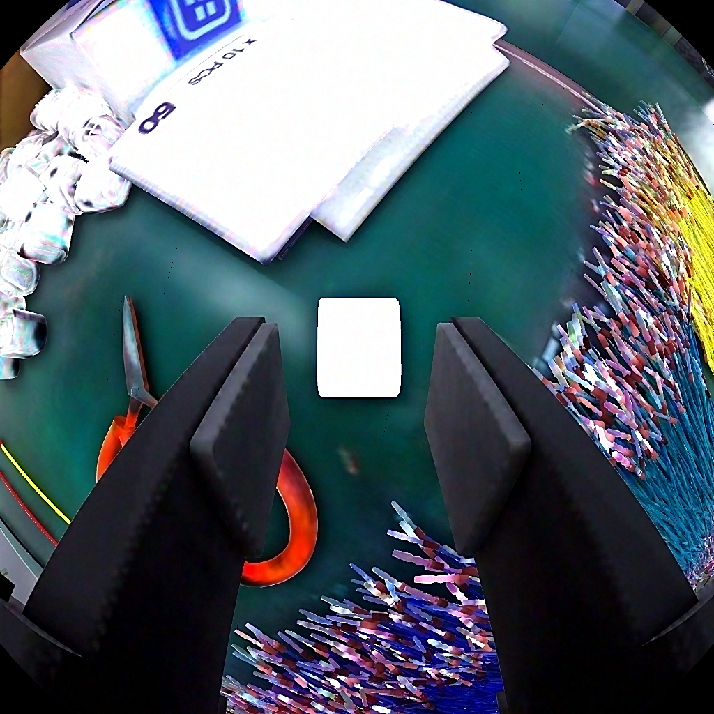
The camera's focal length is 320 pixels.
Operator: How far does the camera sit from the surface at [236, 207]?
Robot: Approximately 3.5 inches.
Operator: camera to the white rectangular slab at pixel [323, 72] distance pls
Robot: It's 3.7 inches away.
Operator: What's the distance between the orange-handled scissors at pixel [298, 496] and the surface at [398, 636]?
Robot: I get 2.5 inches.
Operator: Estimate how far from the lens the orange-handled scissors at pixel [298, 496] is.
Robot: Approximately 3.7 inches.
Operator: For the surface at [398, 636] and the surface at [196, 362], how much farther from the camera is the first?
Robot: Around 1.4 inches, I think.
